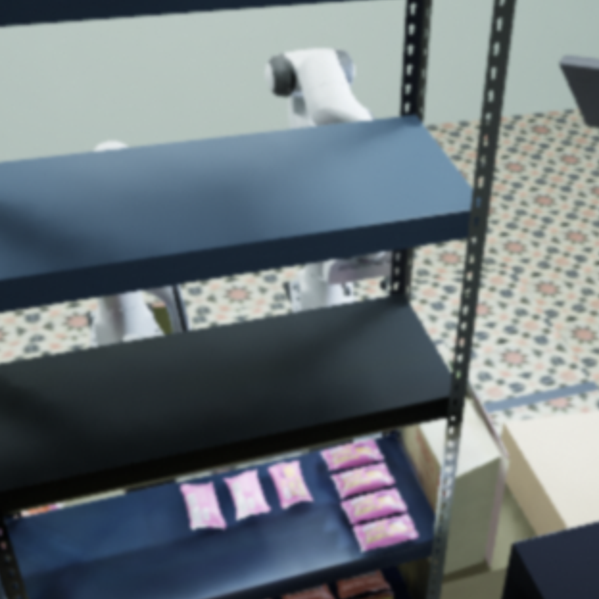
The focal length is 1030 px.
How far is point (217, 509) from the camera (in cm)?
226.8
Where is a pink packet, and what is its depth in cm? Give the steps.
Location: (377, 477)
Endpoints: (336, 486), (387, 473)
Size in pixels = √((387 − 336)² + (486 − 473)²) = 53 px
True size ≈ 12.4 cm
Depth = focal length × true size ÷ size in pixels = 1030 × 12.4 ÷ 53 = 241.0 cm
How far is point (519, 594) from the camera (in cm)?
205.8
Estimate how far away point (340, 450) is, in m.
2.42
